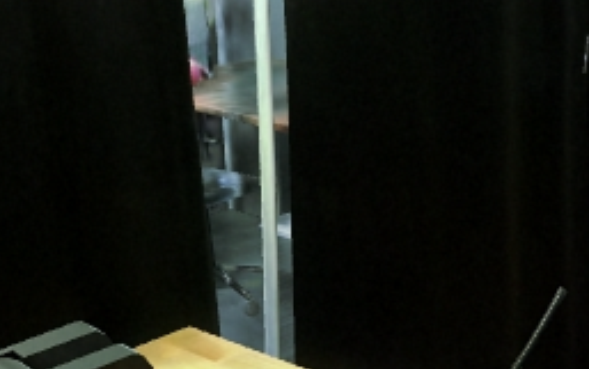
Question: closer to camera: the spot at pixel (388, 365) or the spot at pixel (99, 347)? Answer in a sentence.
Answer: Between the spot at pixel (388, 365) and the spot at pixel (99, 347), the one that comes first in depth is the spot at pixel (99, 347).

Question: Compute the depth of the spot at pixel (303, 51) in camera coordinates. Answer in a sentence.
Answer: The camera is separated from the spot at pixel (303, 51) by 1.84 m.

Question: What's the z-distance of the spot at pixel (163, 310) from the camera? Use a full sentence.
Answer: The distance between the camera and the spot at pixel (163, 310) comes out to 2.01 m.

Question: Report the depth value at the spot at pixel (319, 37). Answer in a sentence.
Answer: The camera depth at the spot at pixel (319, 37) is 1.82 m.

Question: Along the viewing direction, how far away is the spot at pixel (340, 14)? Answer in a sentence.
Answer: The camera depth at the spot at pixel (340, 14) is 1.80 m.

